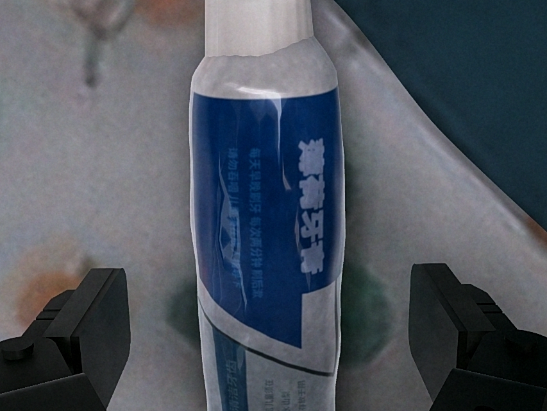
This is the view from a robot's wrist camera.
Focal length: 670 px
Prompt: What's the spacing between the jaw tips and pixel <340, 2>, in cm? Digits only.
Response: 8.3

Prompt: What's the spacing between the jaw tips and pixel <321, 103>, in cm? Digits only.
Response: 4.7

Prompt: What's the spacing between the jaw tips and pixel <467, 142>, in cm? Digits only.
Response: 7.7

